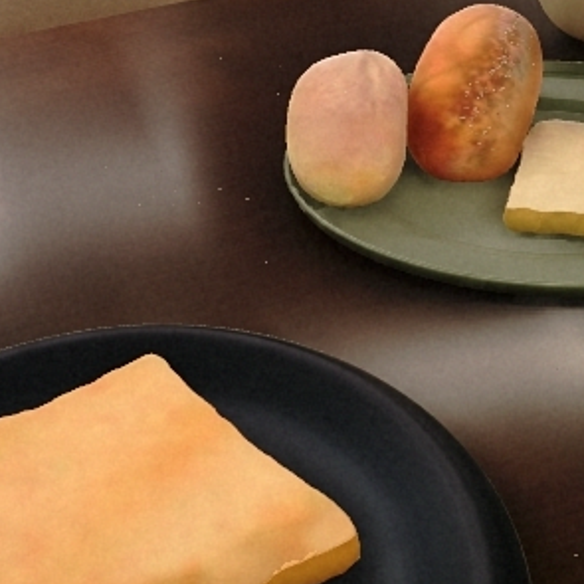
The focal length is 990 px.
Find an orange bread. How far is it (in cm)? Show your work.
Position in the image: (484, 68)
Edge pixels: (412, 77), (534, 110)
Apparent span = sqrt((534 - 412)^2 + (110 - 77)^2) = 126 px
Actual span ≈ 6.8 cm
Distance = focal length * actual span / apparent span = 990 * 6.8 / 126 = 53.4 cm
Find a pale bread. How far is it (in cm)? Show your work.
Position in the image: (367, 147)
Edge pixels: (287, 128), (405, 128)
Apparent span = 405 - 287 = 118 px
Actual span ≈ 6.1 cm
Distance = focal length * actual span / apparent span = 990 * 6.1 / 118 = 51.2 cm
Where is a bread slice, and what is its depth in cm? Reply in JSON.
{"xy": [177, 521], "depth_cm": 31.4}
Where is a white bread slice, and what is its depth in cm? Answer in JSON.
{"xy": [583, 165], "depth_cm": 49.4}
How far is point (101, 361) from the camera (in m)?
0.409
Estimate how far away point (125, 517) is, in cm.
31.8
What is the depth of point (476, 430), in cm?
36.6
